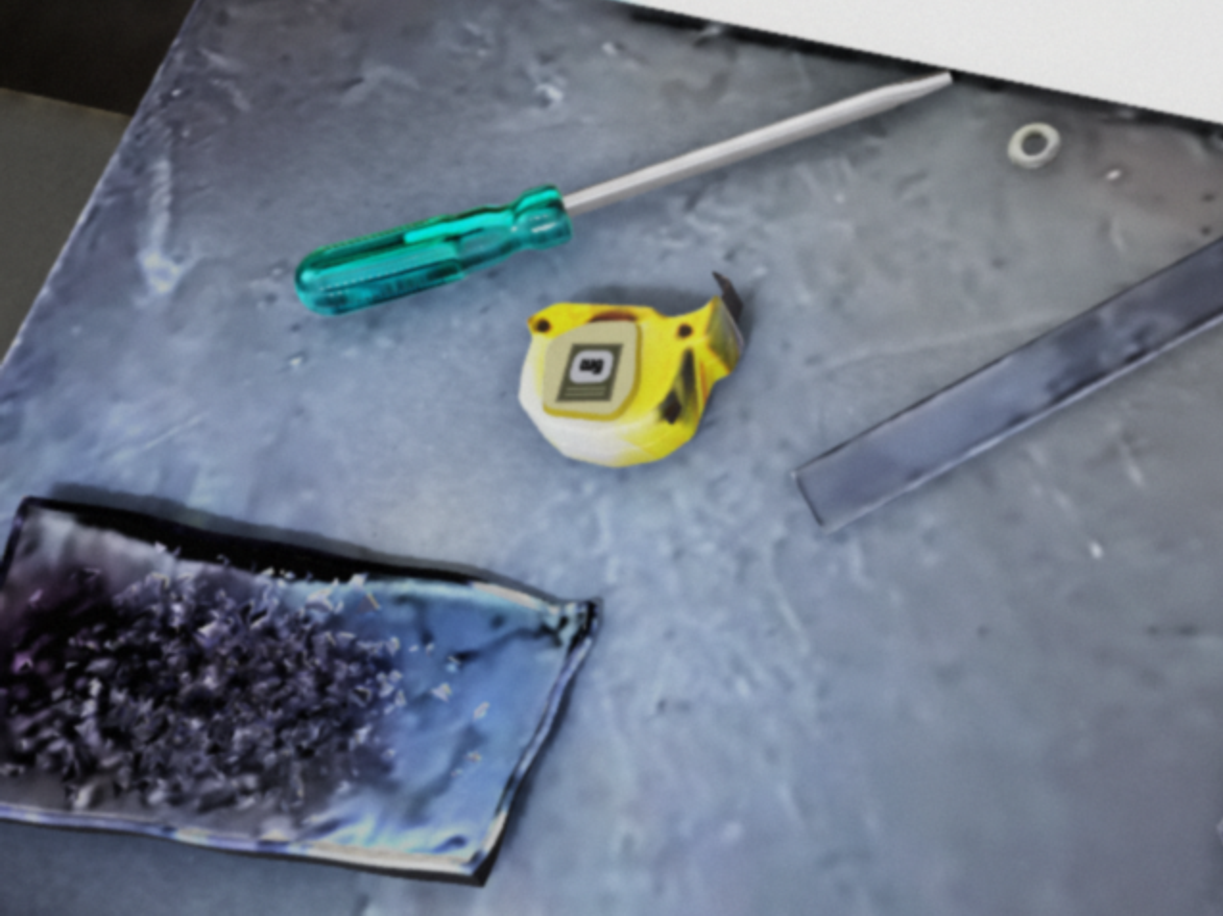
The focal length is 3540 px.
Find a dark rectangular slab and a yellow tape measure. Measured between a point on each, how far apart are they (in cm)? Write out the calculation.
Dark rectangular slab: pixel (156, 726), depth ≈ 110.8 cm
Yellow tape measure: pixel (582, 379), depth ≈ 110.8 cm
Offset across the image ≈ 17.2 cm
Depth offset = 110.8 - 110.8 = 0.0 cm
Straight-line distance = √(offset across the image² + depth offset²) = √(17.2² + 0.0²) = 17.2 cm
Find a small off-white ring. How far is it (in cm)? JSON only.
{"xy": [1037, 164], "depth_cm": 113.3}
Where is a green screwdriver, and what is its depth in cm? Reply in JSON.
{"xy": [459, 248], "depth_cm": 116.1}
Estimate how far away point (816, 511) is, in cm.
108.9
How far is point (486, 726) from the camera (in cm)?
107.7
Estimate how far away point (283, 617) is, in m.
1.120
